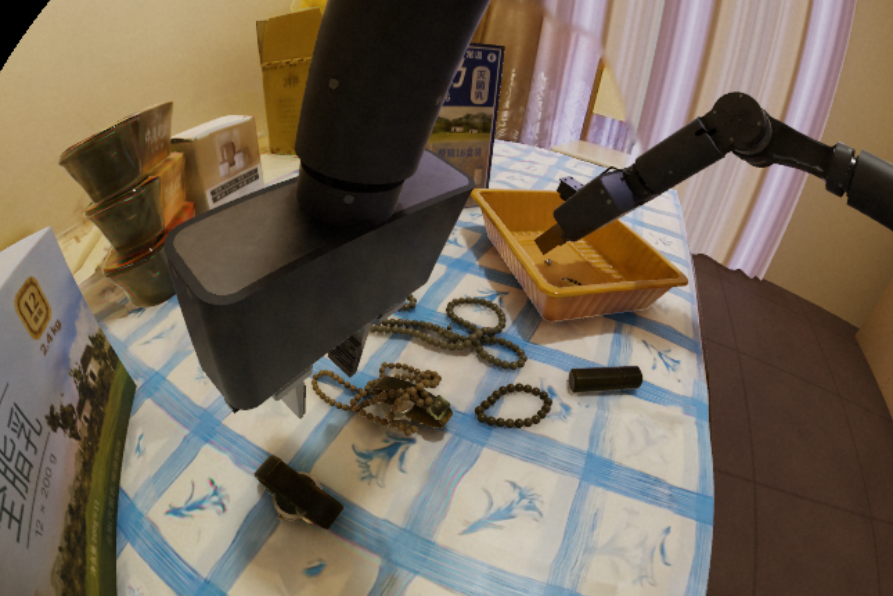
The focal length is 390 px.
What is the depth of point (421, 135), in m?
0.111
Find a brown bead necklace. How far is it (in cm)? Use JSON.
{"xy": [436, 379], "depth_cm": 31.6}
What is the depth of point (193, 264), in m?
0.094
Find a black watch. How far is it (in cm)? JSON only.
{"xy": [299, 489], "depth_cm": 24.1}
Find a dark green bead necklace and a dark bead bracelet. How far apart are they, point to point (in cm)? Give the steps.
Dark green bead necklace: pixel (481, 334), depth ≈ 39.2 cm
Dark bead bracelet: pixel (546, 408), depth ≈ 34.2 cm
Gap across the image ≈ 9.0 cm
Depth gap = 39.2 - 34.2 = 5.0 cm
Total distance = √(gap across the image² + depth gap²) = √(9.0² + 5.0²) = 10.3 cm
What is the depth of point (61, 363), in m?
0.177
